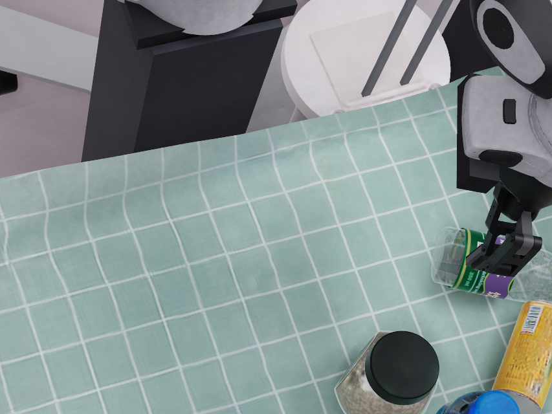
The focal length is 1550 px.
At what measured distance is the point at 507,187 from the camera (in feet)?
4.089

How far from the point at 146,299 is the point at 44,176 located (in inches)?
6.24

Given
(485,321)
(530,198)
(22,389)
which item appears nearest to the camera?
(530,198)

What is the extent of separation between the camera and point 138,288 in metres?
1.443

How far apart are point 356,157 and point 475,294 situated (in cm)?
17.9

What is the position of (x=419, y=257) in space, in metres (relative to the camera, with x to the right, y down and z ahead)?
(0.140, 0.049, 1.508)

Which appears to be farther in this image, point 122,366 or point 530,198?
point 122,366

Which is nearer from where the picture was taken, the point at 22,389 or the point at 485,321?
the point at 22,389

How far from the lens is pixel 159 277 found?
1451mm

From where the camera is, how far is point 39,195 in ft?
4.816

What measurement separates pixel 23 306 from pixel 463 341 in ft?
1.368

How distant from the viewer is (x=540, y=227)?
1.546 meters

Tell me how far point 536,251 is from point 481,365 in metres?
0.245

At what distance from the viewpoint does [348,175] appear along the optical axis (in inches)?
60.13

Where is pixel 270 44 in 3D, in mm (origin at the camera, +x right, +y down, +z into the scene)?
(-5, -170, 1620)

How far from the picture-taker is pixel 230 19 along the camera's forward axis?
5.063 ft

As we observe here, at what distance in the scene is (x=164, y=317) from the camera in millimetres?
1436
